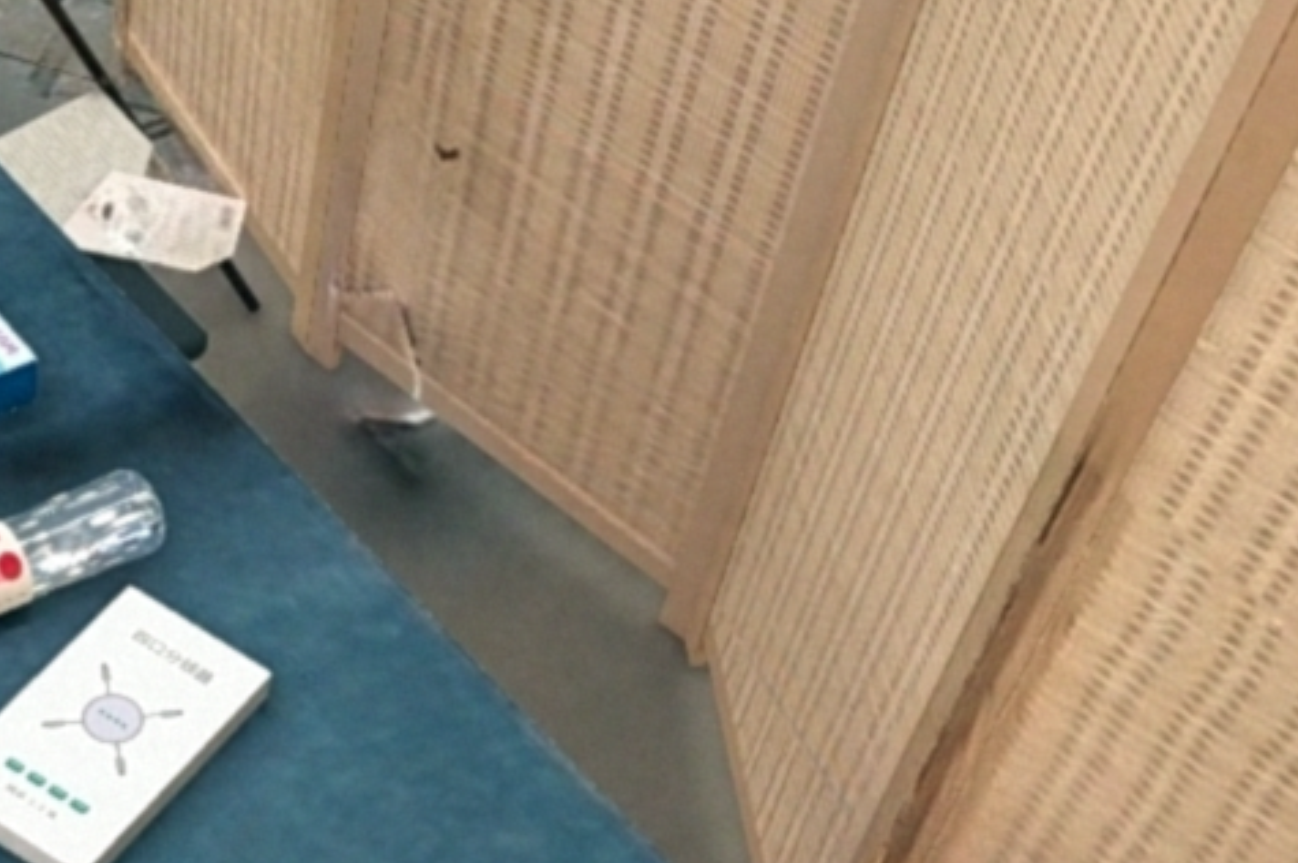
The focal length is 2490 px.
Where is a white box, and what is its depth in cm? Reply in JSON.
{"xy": [162, 722], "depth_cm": 152.2}
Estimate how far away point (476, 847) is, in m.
1.53
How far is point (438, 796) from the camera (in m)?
1.55
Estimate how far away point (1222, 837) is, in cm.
180.7
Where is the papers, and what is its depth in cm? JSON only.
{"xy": [121, 228], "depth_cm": 220.7}
